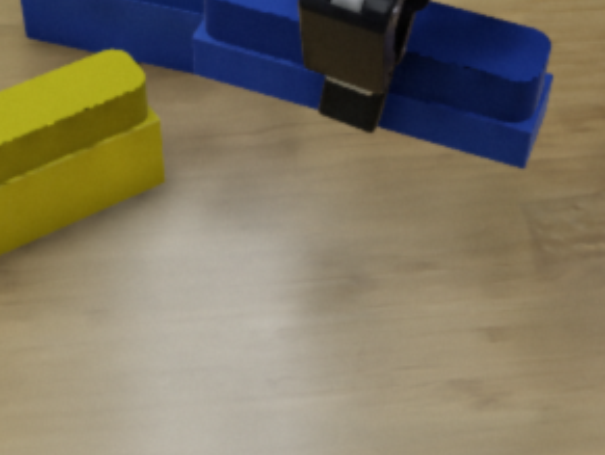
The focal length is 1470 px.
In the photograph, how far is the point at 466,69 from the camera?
489mm

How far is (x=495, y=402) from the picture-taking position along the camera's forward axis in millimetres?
562

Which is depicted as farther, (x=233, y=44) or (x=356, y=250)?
(x=356, y=250)

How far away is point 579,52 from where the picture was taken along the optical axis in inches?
27.52

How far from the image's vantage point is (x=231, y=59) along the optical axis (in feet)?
1.722

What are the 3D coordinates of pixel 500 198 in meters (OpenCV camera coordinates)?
(0.086, -0.013, 0.634)

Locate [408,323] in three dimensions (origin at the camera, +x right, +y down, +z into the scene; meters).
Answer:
(0.042, 0.038, 0.588)

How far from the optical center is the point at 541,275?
1.985 ft

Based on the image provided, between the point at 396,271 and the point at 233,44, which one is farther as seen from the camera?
the point at 396,271

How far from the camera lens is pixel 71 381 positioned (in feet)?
1.862

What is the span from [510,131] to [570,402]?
4.78 inches

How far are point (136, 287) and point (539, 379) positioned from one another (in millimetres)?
165

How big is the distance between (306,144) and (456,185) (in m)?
0.070

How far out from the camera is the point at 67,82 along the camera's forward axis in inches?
23.39

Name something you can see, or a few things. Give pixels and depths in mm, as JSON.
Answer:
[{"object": "long blue block", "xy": [460, 79], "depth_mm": 493}, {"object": "yellow block", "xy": [40, 131], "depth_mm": 578}]

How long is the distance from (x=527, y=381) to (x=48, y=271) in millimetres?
198

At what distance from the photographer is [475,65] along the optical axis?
19.23 inches
